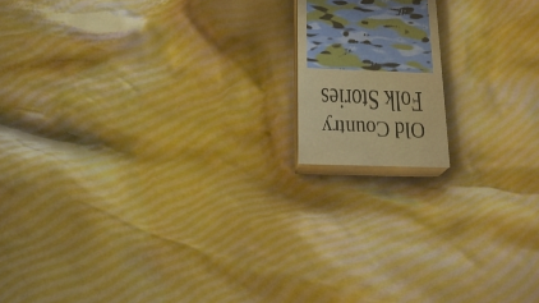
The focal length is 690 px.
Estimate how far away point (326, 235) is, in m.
0.497
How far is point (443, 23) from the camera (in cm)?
59.5
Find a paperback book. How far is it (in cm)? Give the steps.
Pixel: (351, 59)
Endpoints: (293, 54), (440, 54)
Size in pixels = 440 - 293 = 147 px
Actual size ≈ 11.8 cm
Depth = focal length * actual size / size in pixels = 690 * 11.8 / 147 = 55.4 cm
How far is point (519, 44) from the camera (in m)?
0.555
